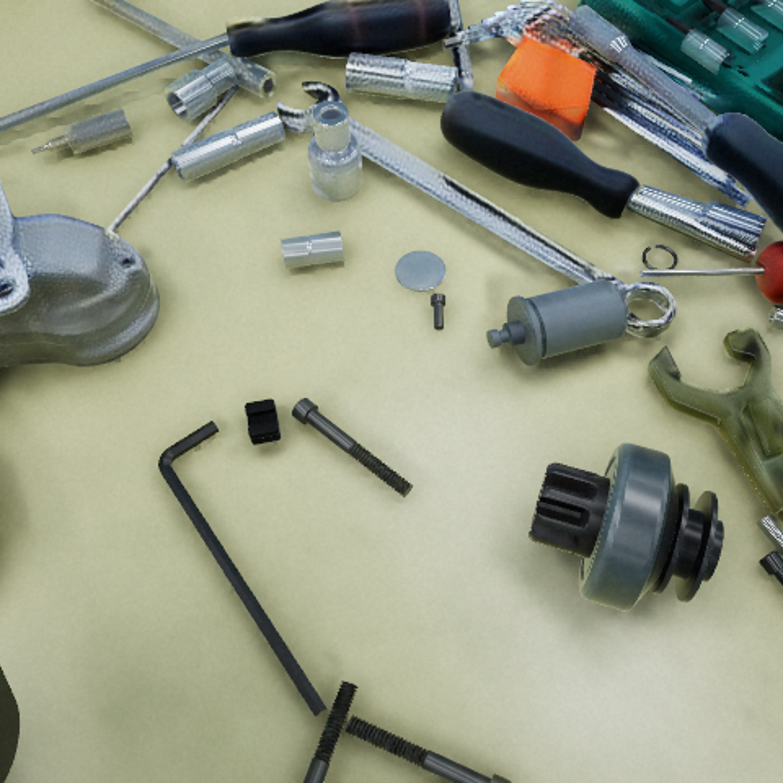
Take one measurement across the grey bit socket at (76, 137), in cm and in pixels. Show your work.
Real size ≈ 4.4 cm
Endpoints: (31, 151), (127, 122)
Apparent size = sqrt((127 - 31)^2 + (151 - 122)^2) = 100 px
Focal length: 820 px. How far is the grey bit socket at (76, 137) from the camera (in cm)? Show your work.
Depth = focal length * real size / apparent size = 820 * 4.4 / 100 = 36.1 cm
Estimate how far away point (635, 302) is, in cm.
32.5
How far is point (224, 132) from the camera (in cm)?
35.8
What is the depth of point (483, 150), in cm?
34.7
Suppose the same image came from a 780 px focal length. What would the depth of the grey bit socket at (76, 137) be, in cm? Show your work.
Depth = focal length * real size / apparent size = 780 * 4.4 / 100 = 34.3 cm
